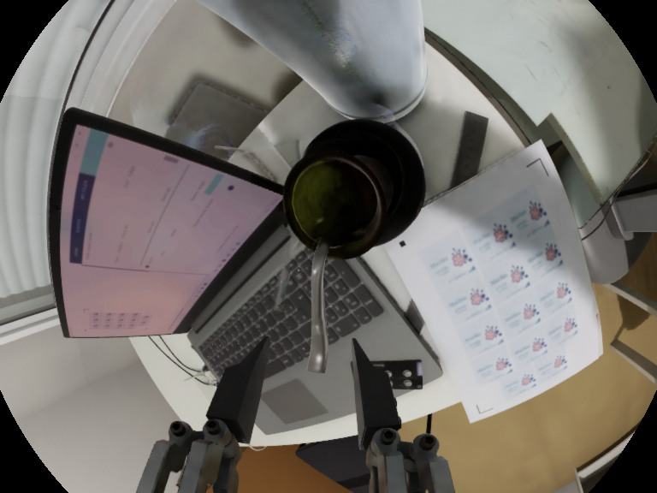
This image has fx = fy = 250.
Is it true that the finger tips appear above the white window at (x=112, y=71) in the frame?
no
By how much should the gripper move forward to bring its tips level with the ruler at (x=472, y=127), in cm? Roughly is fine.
13
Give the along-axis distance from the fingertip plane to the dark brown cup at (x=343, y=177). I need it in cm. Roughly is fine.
6
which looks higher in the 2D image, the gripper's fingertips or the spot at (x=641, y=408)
the gripper's fingertips
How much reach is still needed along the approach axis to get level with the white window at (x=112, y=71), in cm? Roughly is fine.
9
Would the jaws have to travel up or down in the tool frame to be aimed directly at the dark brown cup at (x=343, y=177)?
up
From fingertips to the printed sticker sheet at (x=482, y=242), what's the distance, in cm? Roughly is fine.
19
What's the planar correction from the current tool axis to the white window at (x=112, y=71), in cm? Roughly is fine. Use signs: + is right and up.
-22, 22
